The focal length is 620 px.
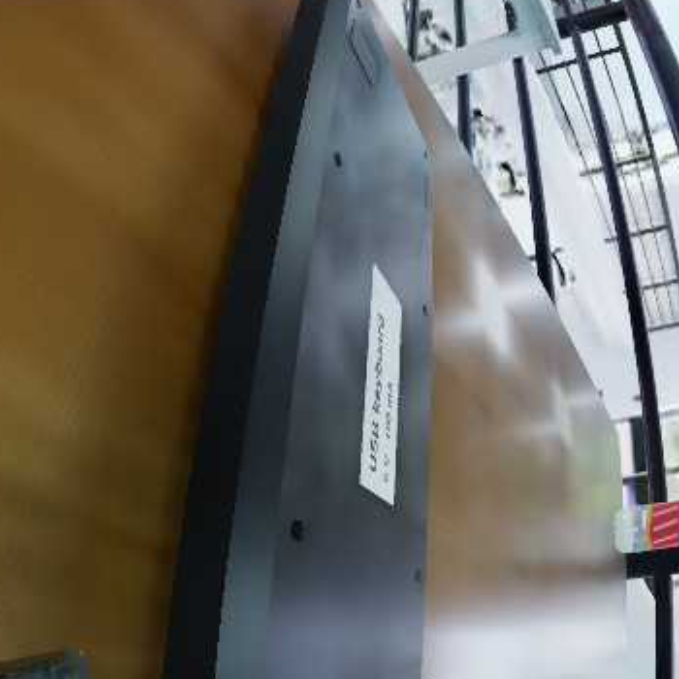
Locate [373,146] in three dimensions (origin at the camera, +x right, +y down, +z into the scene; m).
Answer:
(0.013, -0.073, 0.225)

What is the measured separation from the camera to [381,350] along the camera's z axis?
204mm

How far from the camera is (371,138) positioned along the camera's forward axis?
0.735 ft

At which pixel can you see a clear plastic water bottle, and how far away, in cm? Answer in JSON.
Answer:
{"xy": [658, 528], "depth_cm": 70.1}

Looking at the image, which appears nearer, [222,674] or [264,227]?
[222,674]

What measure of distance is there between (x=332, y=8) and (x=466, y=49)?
134.4 cm

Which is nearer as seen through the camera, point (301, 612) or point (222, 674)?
point (222, 674)

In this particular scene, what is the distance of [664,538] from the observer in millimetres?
697

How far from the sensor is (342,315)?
0.177 meters

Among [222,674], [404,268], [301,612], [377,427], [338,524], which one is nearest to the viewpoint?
[222,674]

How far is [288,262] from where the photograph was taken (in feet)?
0.521

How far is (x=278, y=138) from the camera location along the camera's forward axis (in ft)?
0.595

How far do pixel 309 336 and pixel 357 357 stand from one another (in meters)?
0.032

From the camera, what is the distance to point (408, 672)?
19.4 cm

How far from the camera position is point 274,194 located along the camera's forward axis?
170 mm

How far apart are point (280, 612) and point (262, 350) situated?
0.061 metres

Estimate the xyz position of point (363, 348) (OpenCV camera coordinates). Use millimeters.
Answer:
(7, 3, 190)

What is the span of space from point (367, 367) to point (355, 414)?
18 millimetres
